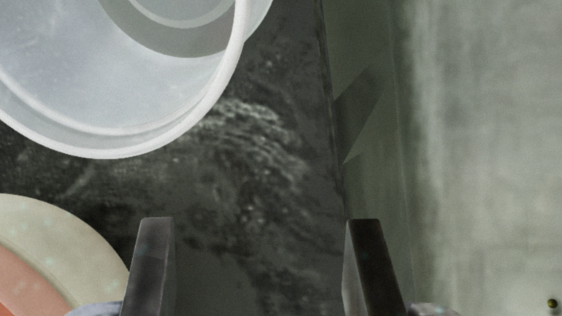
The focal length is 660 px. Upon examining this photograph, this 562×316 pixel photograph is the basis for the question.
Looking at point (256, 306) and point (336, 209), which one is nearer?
point (336, 209)

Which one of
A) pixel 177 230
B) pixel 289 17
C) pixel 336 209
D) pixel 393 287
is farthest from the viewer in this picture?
pixel 177 230

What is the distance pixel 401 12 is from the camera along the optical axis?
14.80 inches

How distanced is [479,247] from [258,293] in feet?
0.581

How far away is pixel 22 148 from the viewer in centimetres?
32.6

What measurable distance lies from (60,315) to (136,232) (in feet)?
0.271

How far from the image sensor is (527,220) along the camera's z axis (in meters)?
0.413

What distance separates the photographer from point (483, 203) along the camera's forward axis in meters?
0.415

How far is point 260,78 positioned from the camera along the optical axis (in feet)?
0.892

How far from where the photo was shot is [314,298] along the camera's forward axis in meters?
0.305

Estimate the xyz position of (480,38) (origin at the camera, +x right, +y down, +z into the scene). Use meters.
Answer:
(0.112, -0.068, 0.378)

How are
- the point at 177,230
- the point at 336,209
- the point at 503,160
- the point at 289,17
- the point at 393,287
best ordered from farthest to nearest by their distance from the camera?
the point at 503,160 > the point at 177,230 > the point at 336,209 > the point at 289,17 > the point at 393,287

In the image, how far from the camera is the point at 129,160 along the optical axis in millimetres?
309

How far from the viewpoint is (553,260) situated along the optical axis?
419 mm

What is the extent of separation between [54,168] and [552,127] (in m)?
0.277

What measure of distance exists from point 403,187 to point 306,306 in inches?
4.71

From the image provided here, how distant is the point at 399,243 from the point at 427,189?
0.049 m

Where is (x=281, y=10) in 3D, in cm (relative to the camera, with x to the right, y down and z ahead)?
(0.0, -5.8, 25.8)

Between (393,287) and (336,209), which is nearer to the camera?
(393,287)

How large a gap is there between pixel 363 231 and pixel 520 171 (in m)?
0.288

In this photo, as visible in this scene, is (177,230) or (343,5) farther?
(177,230)

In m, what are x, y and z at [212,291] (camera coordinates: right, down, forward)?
(-0.033, 0.065, 0.323)

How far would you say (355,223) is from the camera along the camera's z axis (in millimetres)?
146
